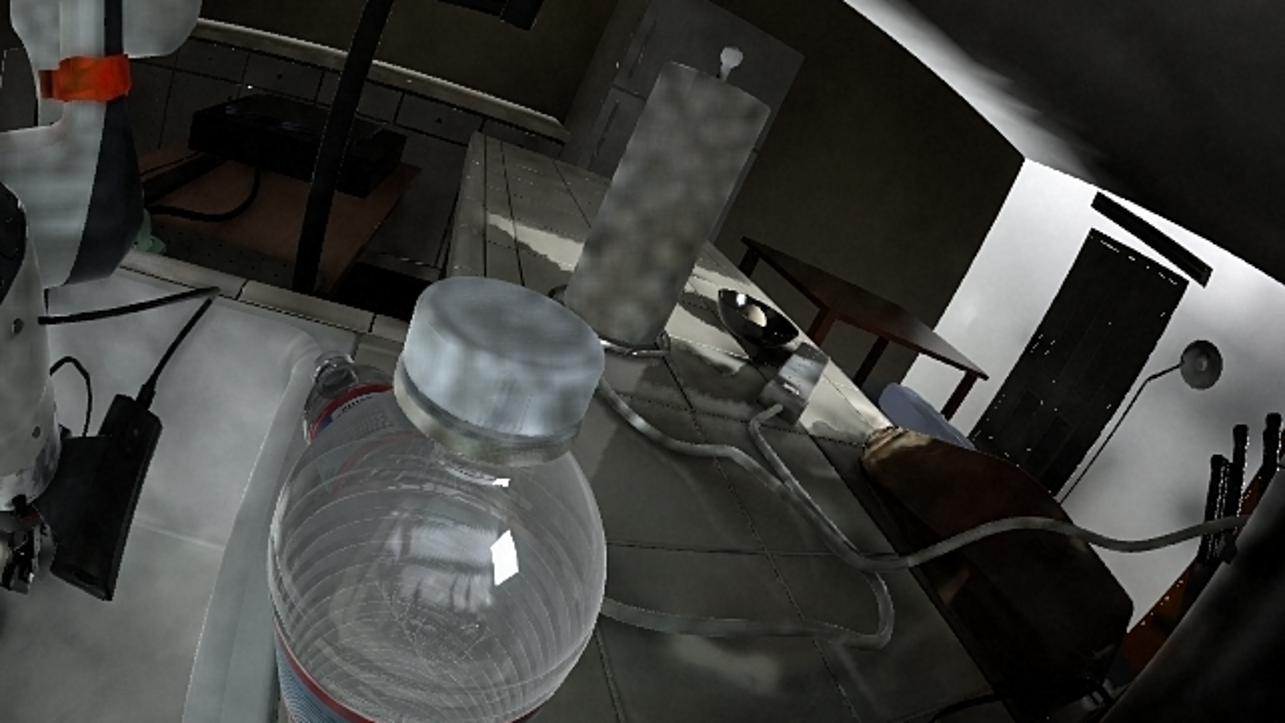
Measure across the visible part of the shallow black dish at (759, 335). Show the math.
True span ≈ 11.9 cm
Edge pixels: (716, 302), (791, 340)
Apparent span = √((791 − 716)² + (340 − 302)²) = 84 px
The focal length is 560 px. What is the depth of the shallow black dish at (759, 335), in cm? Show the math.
Depth = focal length × true span / apparent span = 560 × 11.9 / 84 = 79.3 cm
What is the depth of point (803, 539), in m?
0.416
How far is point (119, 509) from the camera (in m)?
0.225
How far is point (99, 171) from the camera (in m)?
0.192
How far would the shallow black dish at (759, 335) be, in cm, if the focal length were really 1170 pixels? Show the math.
Depth = focal length × true span / apparent span = 1170 × 11.9 / 84 = 165.8 cm
